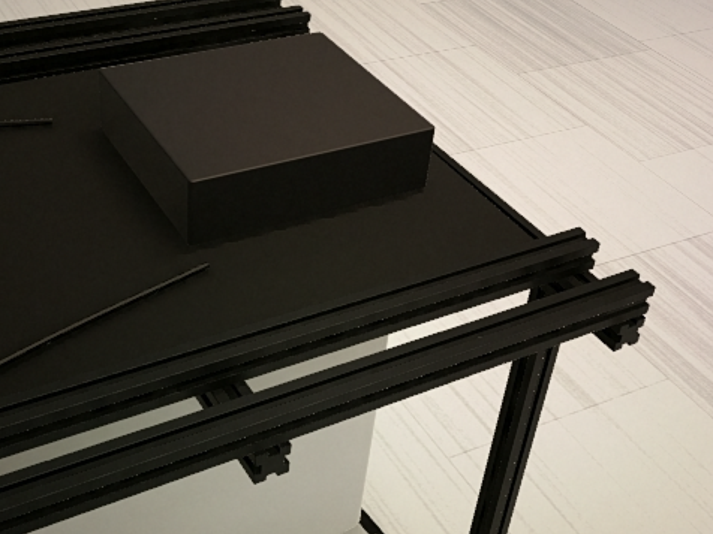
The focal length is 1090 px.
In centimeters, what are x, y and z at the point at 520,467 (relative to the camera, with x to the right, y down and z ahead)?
(17.7, 21.7, 119.0)

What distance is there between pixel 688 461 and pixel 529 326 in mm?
1114

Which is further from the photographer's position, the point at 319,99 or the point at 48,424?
the point at 319,99

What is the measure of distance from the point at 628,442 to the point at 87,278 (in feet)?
4.081

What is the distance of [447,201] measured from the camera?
108.5cm

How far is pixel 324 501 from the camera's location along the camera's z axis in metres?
1.251

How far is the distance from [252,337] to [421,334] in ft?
4.100

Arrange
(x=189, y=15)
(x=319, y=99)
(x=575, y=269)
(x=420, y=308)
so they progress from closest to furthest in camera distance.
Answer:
(x=420, y=308), (x=575, y=269), (x=319, y=99), (x=189, y=15)

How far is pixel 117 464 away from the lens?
73.5cm

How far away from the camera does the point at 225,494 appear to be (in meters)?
1.130

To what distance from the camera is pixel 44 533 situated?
3.271 ft

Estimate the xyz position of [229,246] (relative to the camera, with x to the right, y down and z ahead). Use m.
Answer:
(-0.115, -0.019, 0.990)

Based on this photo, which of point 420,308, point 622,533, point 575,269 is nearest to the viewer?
point 420,308

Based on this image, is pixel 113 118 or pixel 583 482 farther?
pixel 583 482

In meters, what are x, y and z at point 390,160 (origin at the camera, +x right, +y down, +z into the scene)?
(0.032, -0.102, 1.053)

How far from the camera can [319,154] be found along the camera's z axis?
100.1cm

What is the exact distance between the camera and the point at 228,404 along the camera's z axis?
2.599 feet

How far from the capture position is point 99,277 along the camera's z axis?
93.5 cm

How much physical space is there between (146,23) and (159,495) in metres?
0.593

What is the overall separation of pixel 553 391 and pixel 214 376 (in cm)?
125.7

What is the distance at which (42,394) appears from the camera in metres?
0.781

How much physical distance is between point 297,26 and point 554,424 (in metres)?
0.910

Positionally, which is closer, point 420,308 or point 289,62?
point 420,308
